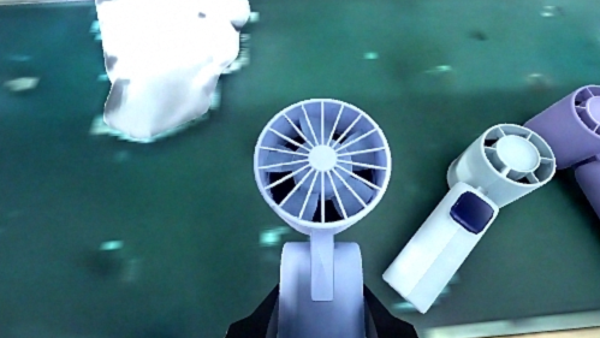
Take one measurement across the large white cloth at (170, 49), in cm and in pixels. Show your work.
True size ≈ 14.5 cm
Endpoints: (103, 54), (239, 45)
Size in pixels = √((239 - 103)² + (54 - 45)²) = 136 px
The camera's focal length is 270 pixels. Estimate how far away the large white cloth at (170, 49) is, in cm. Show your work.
Distance from the camera = focal length · true size / size in pixels = 270 · 14.5 / 136 = 28.8 cm
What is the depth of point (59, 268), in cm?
21.1
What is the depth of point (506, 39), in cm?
32.5
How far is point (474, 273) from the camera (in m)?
0.211
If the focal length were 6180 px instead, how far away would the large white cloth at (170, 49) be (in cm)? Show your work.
Distance from the camera = focal length · true size / size in pixels = 6180 · 14.5 / 136 = 658.9 cm
